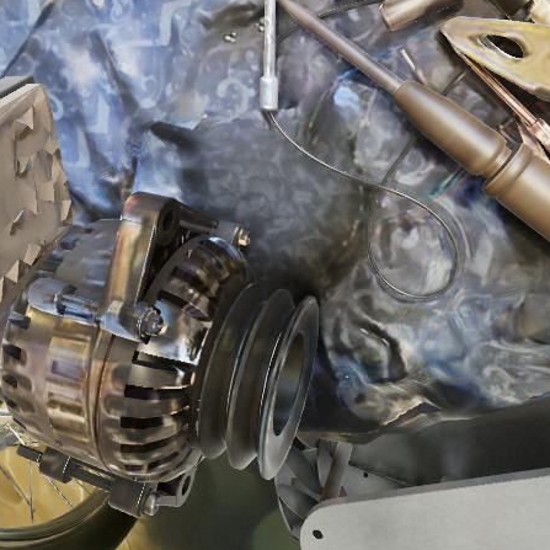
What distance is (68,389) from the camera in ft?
0.879

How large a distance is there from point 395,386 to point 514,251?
0.117 m

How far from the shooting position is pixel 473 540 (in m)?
0.609

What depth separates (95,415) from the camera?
0.875 feet

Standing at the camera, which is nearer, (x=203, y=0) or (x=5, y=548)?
(x=203, y=0)

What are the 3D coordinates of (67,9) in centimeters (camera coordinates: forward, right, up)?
(31.4, -13.5, 17.3)

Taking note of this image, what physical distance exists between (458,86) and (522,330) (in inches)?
5.65

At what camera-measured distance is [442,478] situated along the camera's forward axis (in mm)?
764

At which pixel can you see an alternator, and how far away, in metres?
(191, 362), 0.268 metres

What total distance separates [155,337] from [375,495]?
45.8cm

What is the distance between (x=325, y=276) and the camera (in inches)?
13.57

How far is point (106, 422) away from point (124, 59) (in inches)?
8.06

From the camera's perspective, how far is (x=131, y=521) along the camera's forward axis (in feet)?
3.116

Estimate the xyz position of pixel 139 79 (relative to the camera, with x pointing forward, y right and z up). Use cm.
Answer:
(31.5, -8.6, 12.5)

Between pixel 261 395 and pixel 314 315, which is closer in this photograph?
pixel 261 395

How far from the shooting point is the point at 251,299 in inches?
11.60

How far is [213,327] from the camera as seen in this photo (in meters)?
0.279

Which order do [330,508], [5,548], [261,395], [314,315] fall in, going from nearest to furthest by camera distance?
[261,395] → [314,315] → [330,508] → [5,548]
